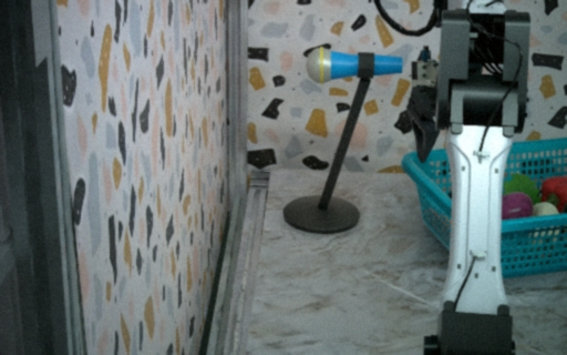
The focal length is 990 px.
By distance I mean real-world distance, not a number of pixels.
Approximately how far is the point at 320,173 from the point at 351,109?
1.022 ft

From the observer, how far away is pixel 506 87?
1.018m

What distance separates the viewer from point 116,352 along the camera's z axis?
0.801 meters

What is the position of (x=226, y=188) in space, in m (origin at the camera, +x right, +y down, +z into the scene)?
(-0.100, 0.018, 1.736)

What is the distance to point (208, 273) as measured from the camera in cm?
147.8

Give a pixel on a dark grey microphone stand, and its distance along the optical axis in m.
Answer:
(307, 209), 1.524 m

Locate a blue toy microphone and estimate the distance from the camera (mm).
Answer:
(327, 69), 1338 mm

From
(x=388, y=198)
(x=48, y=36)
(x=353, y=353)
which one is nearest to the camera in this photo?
(x=48, y=36)

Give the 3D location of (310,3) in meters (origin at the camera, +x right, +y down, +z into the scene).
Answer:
(0.044, -0.283, 1.617)

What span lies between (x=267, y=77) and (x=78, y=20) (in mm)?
1014

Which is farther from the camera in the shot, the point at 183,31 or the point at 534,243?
the point at 534,243

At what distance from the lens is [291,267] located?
1.384 metres

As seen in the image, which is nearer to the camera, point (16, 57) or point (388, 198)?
point (16, 57)

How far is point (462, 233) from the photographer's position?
0.987m

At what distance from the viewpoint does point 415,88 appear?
52.68 inches

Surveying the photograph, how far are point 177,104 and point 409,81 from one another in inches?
23.81

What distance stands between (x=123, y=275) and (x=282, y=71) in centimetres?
88.0

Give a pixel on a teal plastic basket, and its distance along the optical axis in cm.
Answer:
(553,259), 136.7 cm

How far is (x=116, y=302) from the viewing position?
31.58 inches

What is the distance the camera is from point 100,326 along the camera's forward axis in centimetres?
73.3
